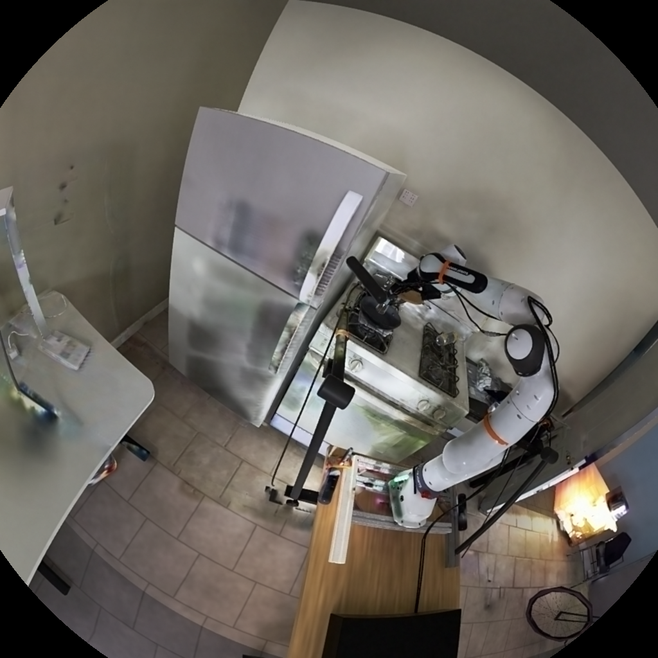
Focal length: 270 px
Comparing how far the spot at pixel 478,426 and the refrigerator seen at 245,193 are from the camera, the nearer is the spot at pixel 478,426.
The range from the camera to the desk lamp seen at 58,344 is 643 mm.
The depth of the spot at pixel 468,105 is 966 mm.
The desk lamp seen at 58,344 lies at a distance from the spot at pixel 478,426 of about 1385 mm.
